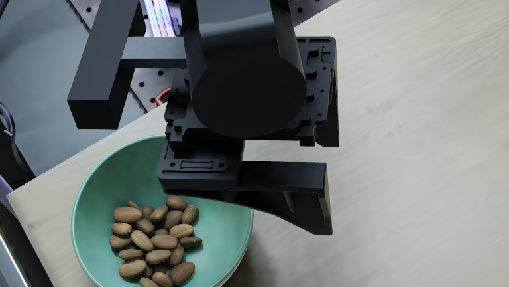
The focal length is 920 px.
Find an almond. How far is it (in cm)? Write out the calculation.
Pixel: (126, 228)
Edge pixels: (111, 228), (131, 228)
Span in pixels = 131 - 111 = 20 px
Real span ~ 1.8 cm
Depth = focal length * real span / span in pixels = 920 * 1.8 / 20 = 82.8 cm
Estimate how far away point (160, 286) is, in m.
0.781
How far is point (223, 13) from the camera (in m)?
0.430
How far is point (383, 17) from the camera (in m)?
0.893
